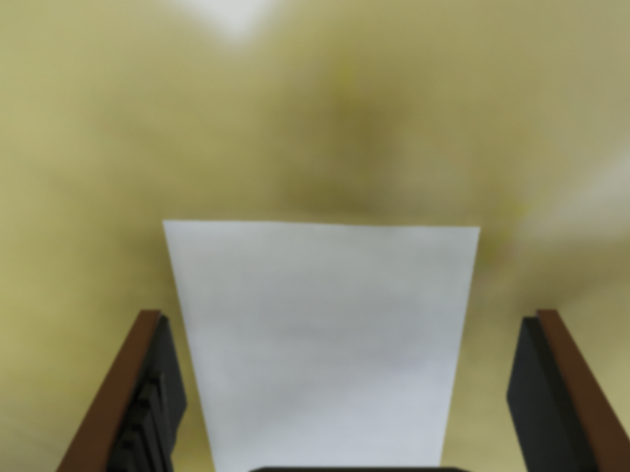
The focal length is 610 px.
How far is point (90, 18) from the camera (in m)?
0.111
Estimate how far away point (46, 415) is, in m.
0.183
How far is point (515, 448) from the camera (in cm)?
18.6
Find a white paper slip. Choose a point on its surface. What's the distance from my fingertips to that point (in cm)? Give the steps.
Where the fingertips would meet: at (348, 358), depth ≈ 13.3 cm
White paper slip: at (324, 338), depth ≈ 15.6 cm
Forward = object depth − fingertip depth = 15.6 − 13.3 = 2.3 cm
Right of the fingertips ≈ -0.6 cm
Down from the fingertips ≈ 0.1 cm
Straight-line distance = √(forward² + right² + down²) = √(2.3² + (-0.6)² + 0.1²) = 2.4 cm
